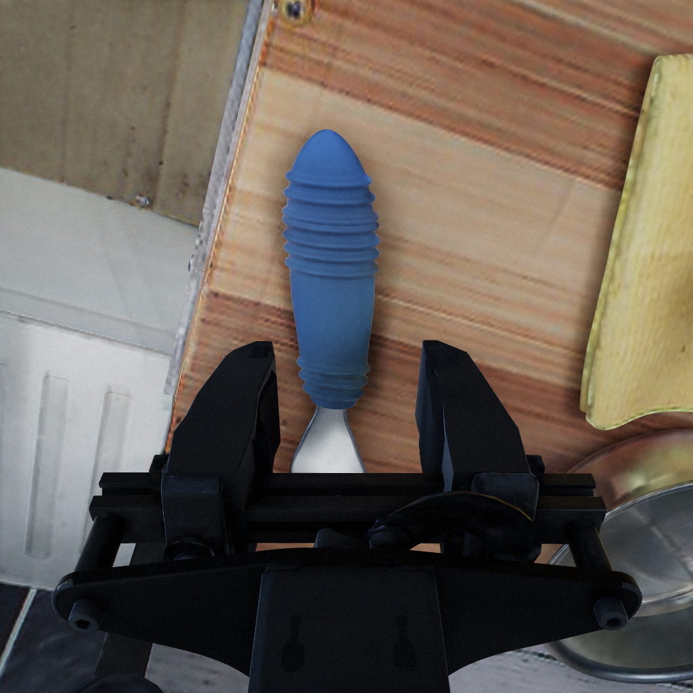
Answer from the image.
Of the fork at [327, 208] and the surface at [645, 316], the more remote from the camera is the surface at [645, 316].
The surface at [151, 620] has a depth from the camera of 0.12 m.
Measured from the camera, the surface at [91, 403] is 0.21 m away.
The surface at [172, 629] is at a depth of 0.12 m.
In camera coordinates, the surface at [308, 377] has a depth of 0.19 m.
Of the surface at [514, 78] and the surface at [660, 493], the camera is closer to the surface at [514, 78].
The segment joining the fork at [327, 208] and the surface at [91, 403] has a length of 0.10 m.
